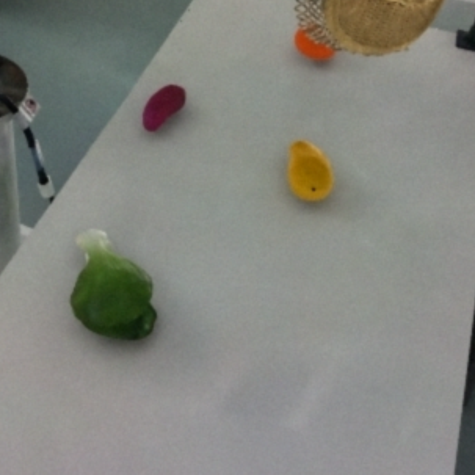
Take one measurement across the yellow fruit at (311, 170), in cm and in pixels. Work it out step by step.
True size ≈ 6.3 cm
Edge pixels: (288, 170), (332, 170)
Size in the image = 332 - 288 = 44 px
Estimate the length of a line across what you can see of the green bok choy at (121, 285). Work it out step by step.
True size ≈ 9.2 cm
Edge pixels: (77, 282), (151, 288)
Size in the image = √((151 - 77)² + (288 - 282)²) = 74 px
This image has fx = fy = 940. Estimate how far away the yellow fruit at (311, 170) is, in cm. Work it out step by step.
Distance = focal length · true size / size in the image = 940 · 6.3 / 44 = 134.6 cm
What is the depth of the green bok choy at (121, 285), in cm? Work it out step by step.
Distance = focal length · true size / size in the image = 940 · 9.2 / 74 = 116.9 cm
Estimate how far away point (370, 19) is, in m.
1.468
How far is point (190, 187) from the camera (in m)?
1.394
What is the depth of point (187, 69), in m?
1.640
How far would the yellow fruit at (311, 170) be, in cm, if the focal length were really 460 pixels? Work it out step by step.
Distance = focal length · true size / size in the image = 460 · 6.3 / 44 = 65.9 cm
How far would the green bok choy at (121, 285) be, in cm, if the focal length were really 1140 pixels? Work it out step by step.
Distance = focal length · true size / size in the image = 1140 · 9.2 / 74 = 141.7 cm
